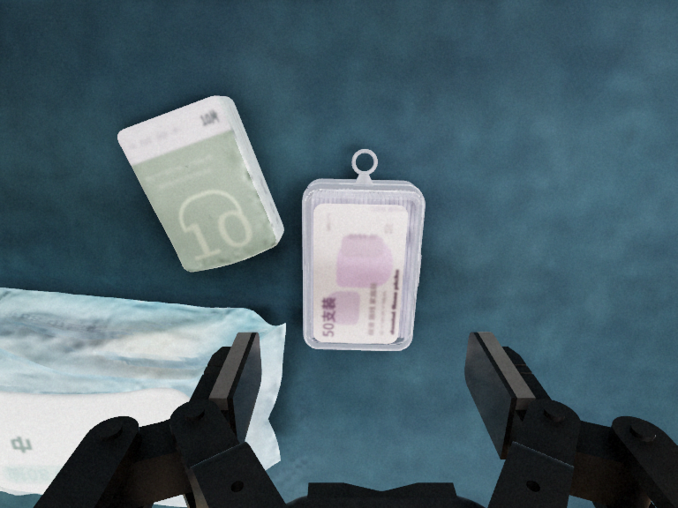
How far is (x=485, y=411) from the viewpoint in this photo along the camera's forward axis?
0.433ft

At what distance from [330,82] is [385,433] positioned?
0.213 meters

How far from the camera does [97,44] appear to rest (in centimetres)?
18.9

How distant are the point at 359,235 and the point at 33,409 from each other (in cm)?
17.4

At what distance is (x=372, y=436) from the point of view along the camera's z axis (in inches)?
10.52

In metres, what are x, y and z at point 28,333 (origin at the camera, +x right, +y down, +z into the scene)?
(-0.155, 0.040, 0.205)

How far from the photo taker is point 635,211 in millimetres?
214

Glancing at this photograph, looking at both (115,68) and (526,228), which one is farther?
(526,228)

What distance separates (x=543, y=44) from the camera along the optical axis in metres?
0.188

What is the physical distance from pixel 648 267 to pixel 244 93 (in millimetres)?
232

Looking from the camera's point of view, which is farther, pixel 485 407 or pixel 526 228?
pixel 526 228

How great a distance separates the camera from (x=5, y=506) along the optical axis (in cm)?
29.2

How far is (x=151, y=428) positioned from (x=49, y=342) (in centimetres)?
13.7

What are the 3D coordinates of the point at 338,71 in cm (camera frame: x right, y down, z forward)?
(0.0, -8.5, 19.2)

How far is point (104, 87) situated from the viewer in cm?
19.5

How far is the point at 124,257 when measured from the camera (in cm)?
22.5

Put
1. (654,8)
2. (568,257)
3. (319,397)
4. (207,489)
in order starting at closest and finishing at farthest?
1. (207,489)
2. (654,8)
3. (568,257)
4. (319,397)
